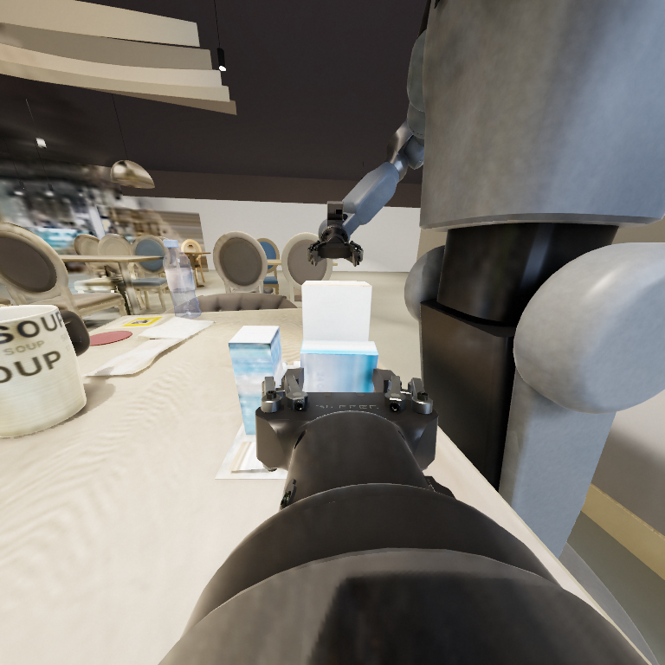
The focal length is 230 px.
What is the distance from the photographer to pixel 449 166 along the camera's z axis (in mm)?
227

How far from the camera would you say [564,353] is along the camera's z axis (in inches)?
6.57

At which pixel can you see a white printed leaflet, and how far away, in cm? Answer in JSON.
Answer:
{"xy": [238, 439], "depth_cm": 25.1}

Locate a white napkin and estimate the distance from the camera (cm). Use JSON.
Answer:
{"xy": [179, 326], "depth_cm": 58.0}

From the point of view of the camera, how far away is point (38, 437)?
25.2 centimetres

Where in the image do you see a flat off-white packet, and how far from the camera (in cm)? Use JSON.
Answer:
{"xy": [125, 362], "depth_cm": 39.6}

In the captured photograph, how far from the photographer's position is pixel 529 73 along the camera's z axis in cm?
15.6

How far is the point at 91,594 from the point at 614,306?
0.378m

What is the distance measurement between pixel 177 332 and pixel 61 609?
48.9 cm

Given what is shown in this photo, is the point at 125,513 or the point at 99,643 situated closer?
the point at 99,643

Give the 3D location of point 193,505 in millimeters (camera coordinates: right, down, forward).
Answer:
(-115, 143, 188)

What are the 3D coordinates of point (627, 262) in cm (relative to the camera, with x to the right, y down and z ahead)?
(19.8, -4.7, 15.3)

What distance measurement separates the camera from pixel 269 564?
31mm

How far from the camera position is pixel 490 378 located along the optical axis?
0.797 ft

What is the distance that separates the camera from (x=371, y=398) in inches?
5.18

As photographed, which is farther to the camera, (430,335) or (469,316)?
(430,335)

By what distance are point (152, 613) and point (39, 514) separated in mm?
137

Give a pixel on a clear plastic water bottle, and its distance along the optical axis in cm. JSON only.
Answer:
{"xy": [176, 260], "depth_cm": 60.3}

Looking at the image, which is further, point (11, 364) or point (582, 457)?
point (582, 457)

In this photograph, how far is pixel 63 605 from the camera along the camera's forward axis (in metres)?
0.135

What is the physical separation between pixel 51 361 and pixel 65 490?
0.144 metres
